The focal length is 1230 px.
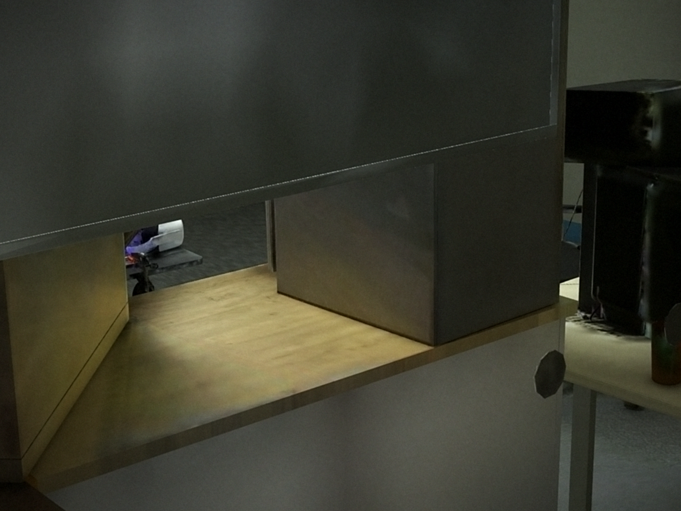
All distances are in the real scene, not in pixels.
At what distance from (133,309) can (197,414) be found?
56.7 cm

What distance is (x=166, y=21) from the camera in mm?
1371

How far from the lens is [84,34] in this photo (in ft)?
4.286

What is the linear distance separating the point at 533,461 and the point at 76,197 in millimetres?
1544

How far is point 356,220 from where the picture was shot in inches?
94.43

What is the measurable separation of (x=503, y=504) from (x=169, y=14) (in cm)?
154.0

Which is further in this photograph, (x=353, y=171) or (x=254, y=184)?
(x=353, y=171)

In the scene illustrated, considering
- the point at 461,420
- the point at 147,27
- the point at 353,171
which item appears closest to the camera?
the point at 147,27

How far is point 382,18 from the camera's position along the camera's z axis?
159.0 centimetres

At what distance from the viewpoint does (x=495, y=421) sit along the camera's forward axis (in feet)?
8.232

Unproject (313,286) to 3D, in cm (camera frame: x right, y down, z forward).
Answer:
(-5.5, 6.4, 253.9)

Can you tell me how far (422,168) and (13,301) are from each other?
2.666 feet

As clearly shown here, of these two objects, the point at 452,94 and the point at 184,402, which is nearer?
the point at 452,94

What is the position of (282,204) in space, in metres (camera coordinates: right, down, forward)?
(-0.121, -0.105, 2.560)

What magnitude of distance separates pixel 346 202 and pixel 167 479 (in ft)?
2.254

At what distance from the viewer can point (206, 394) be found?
211.1cm

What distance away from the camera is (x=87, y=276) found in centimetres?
215.9

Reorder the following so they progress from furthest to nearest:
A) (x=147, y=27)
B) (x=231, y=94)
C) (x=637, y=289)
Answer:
(x=637, y=289) → (x=231, y=94) → (x=147, y=27)

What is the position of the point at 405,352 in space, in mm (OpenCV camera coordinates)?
(120, 180, 2291)

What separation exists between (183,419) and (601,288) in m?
1.320

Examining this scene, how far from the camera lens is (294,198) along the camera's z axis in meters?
2.526

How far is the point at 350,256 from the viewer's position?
2433 millimetres
